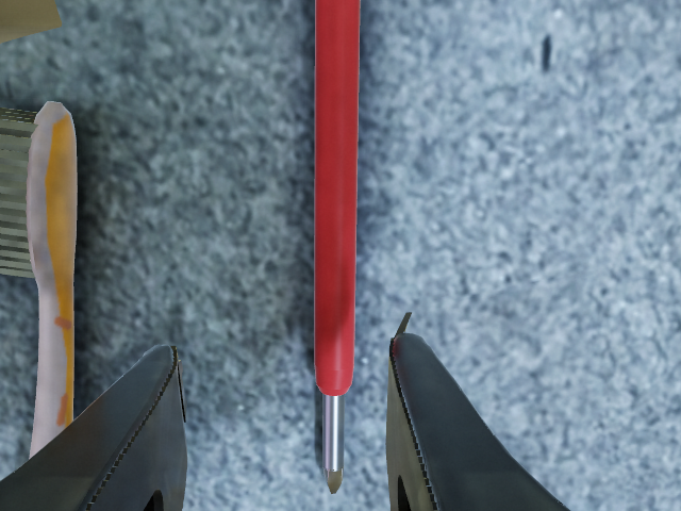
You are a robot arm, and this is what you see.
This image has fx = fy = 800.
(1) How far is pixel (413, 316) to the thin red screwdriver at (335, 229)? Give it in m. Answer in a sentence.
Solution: I get 0.022 m.
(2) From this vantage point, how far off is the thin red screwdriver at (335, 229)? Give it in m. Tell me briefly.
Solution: Depth: 0.123 m.
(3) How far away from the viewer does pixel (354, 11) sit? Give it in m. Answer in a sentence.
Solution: I'd say 0.116 m.
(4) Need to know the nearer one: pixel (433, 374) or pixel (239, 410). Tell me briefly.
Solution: Pixel (433, 374).
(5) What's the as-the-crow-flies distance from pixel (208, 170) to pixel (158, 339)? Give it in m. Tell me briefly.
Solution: Approximately 0.030 m.
